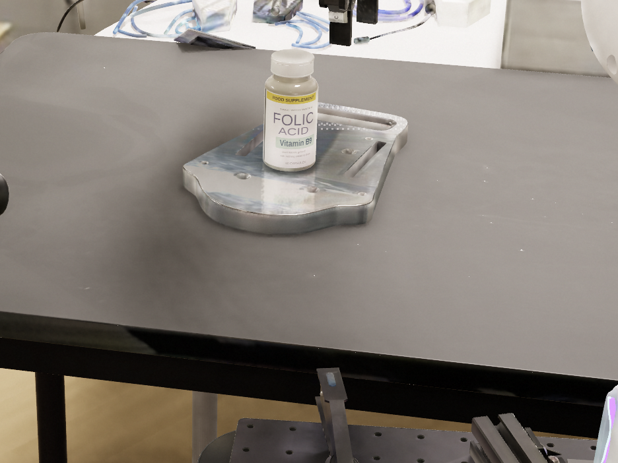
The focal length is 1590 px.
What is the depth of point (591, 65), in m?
1.82
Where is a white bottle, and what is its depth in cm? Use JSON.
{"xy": [300, 117], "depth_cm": 147.3}
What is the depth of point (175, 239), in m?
1.41
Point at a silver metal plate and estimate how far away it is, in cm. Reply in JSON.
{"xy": [356, 177], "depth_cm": 149.2}
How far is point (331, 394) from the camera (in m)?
1.11
